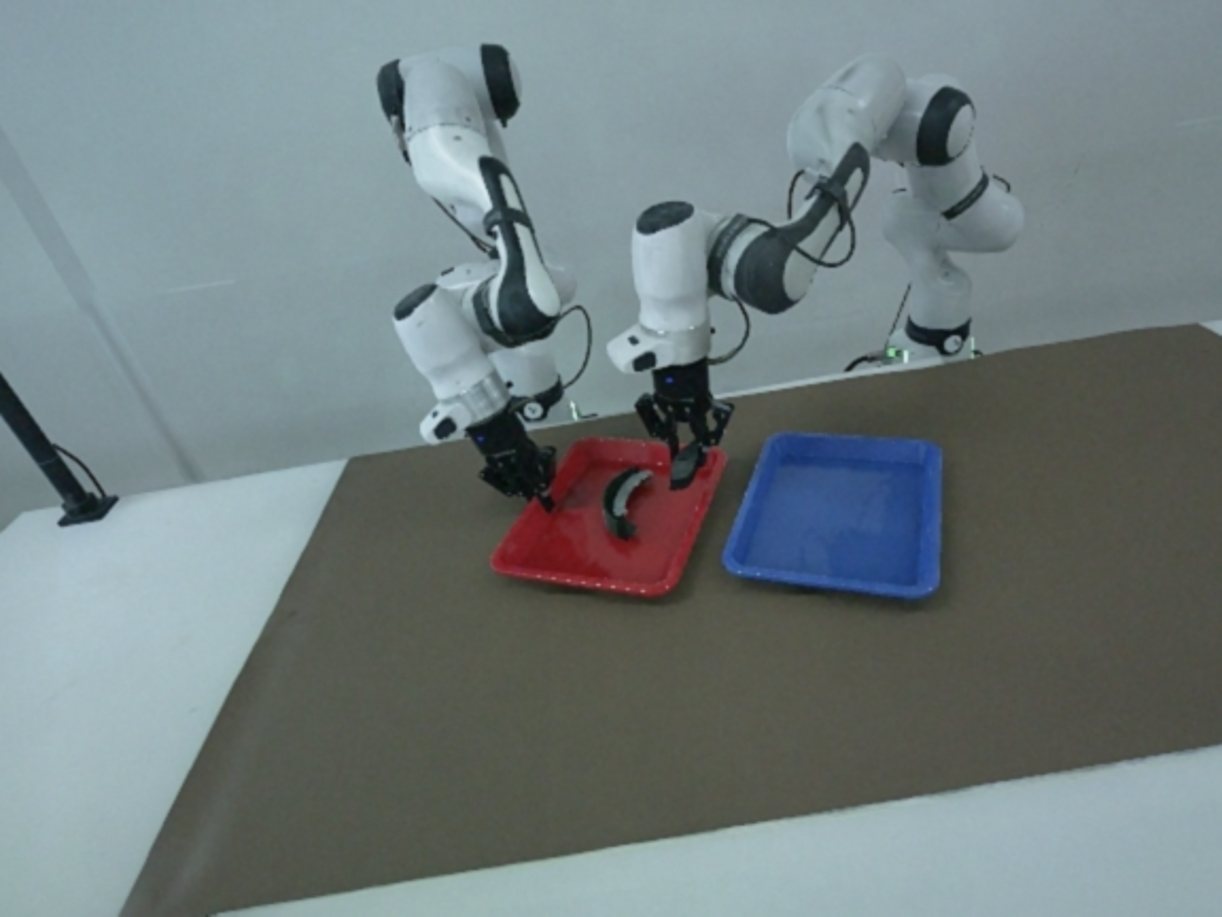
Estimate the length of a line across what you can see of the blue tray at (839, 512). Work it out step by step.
Actual size ≈ 25.9 cm
Edge pixels: (740, 508), (939, 520)
Apparent size = √((939 - 740)² + (520 - 508)²) = 199 px
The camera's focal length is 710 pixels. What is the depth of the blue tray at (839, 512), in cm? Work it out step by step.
Depth = focal length × actual size / apparent size = 710 × 25.9 / 199 = 92.4 cm
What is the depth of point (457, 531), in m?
1.066
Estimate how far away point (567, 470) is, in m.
1.122
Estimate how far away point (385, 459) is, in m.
1.275
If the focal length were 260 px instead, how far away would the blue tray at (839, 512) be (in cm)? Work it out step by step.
Depth = focal length × actual size / apparent size = 260 × 25.9 / 199 = 33.8 cm
